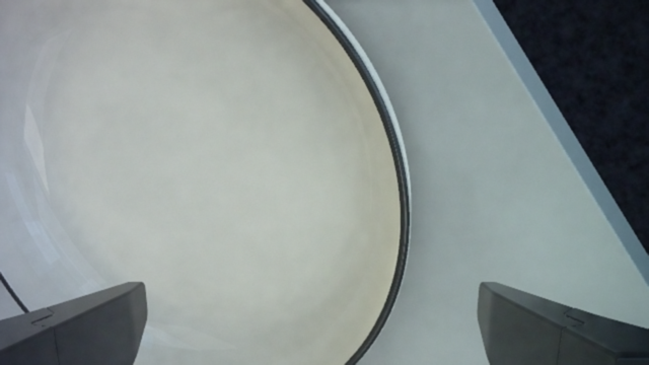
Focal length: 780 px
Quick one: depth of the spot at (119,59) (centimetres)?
29 cm

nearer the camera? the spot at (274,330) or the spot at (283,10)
the spot at (283,10)

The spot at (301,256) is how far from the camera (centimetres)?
29 cm

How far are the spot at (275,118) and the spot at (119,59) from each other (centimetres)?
6 cm

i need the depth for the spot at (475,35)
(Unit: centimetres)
25 cm

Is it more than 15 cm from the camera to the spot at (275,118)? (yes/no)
yes

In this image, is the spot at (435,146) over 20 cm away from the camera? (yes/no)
yes

